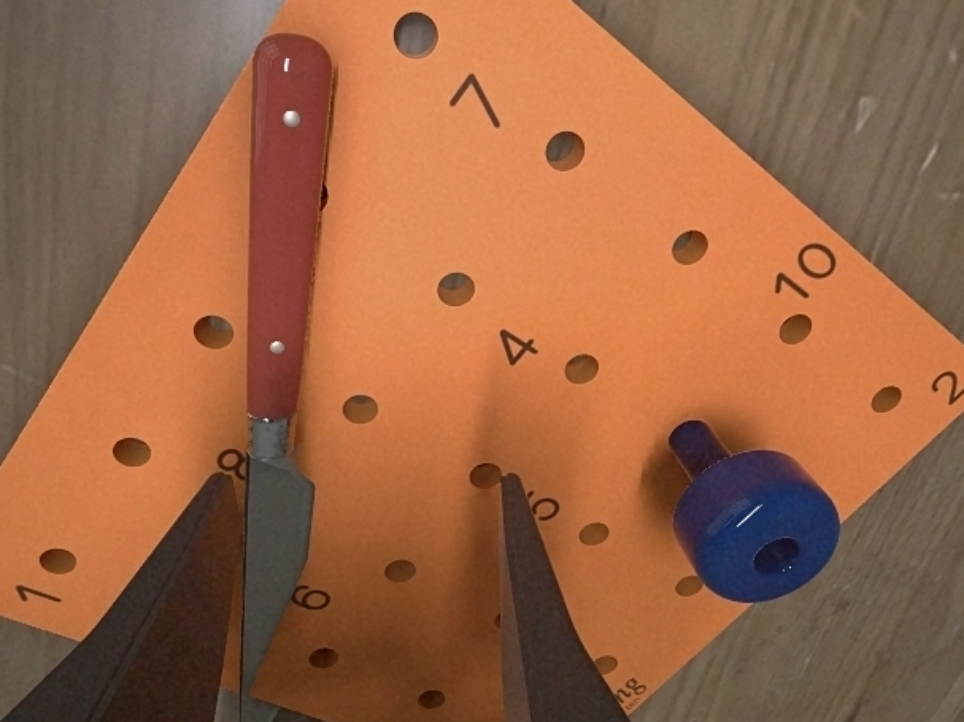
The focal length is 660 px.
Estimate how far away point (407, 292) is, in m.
0.151
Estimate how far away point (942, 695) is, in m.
0.259
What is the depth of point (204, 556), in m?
0.091
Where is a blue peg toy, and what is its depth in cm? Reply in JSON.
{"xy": [788, 522], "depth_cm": 13.7}
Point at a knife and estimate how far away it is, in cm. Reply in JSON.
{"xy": [269, 575], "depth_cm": 17.8}
